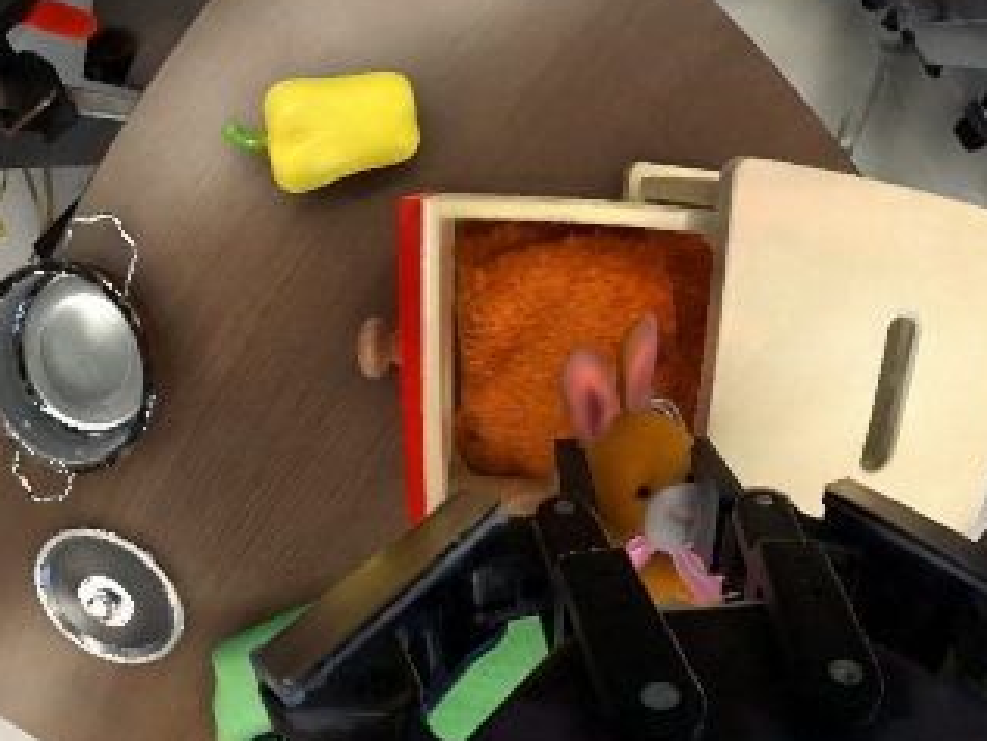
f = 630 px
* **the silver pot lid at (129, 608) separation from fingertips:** 30.0 cm.
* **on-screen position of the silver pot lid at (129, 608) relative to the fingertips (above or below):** Below.
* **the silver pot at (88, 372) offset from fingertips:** Left 23.8 cm, then up 0.6 cm, then forward 9.3 cm.
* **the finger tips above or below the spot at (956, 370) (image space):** Below.
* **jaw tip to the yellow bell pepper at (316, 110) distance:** 16.2 cm.
